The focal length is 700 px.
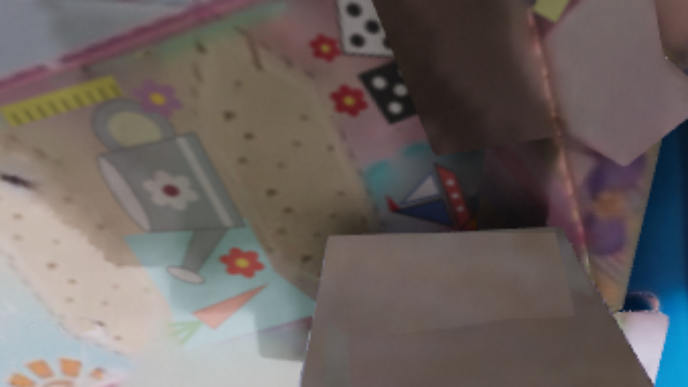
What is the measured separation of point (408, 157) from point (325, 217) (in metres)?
0.023

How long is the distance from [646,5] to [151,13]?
0.086 m

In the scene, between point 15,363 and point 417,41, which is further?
point 15,363

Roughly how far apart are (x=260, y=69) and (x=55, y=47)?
1.44 inches

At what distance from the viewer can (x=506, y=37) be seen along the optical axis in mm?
125

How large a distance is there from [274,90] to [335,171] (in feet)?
0.071

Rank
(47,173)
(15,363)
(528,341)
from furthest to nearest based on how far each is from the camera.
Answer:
(15,363), (47,173), (528,341)

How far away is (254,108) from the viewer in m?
0.136

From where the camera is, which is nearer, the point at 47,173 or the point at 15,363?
the point at 47,173

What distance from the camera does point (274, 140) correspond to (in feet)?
0.461

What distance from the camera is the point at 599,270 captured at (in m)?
0.160

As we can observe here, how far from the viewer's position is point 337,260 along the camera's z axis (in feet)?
0.457

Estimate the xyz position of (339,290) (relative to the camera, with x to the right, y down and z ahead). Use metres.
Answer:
(-0.001, 0.018, 0.132)

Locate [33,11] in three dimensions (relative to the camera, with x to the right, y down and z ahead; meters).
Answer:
(-0.054, -0.032, 0.126)

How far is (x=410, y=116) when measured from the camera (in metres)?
0.138

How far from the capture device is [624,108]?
13.1 centimetres

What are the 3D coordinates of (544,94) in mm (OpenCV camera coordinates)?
(38, -19, 131)

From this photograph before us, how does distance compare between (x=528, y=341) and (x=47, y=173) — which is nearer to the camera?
(x=528, y=341)

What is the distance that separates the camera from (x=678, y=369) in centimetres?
18.2

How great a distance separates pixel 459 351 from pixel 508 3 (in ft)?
0.200

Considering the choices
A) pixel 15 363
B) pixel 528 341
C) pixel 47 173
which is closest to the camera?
pixel 528 341

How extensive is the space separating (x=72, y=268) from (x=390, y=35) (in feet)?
0.291

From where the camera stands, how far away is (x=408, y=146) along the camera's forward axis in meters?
0.142
